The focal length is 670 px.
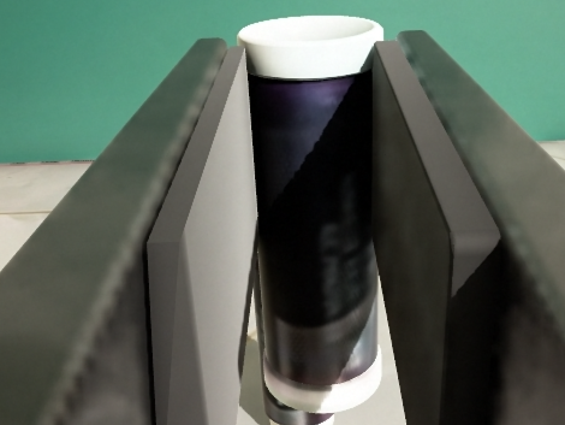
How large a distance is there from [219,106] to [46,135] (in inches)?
14.66

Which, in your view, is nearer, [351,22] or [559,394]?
[559,394]

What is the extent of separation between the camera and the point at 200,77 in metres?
0.070

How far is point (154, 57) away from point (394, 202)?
0.350 meters

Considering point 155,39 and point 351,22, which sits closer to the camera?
point 351,22

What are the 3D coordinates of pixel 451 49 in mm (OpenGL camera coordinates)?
(99, 95, -387)

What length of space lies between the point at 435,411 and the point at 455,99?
0.089 ft

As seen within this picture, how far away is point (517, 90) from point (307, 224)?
1.109 feet

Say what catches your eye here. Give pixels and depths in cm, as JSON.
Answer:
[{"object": "navy thread spool", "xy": [309, 261], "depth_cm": 9.4}]

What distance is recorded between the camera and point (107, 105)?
1.320ft

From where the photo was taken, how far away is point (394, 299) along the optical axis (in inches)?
2.76

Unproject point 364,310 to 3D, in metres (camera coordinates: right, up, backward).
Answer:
(0.012, -0.014, -0.100)

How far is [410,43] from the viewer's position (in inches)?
3.08

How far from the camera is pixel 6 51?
0.396 m

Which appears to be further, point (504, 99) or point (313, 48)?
point (504, 99)

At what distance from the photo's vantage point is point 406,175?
2.26 inches

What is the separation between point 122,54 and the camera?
1.293ft

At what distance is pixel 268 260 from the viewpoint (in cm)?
9.8
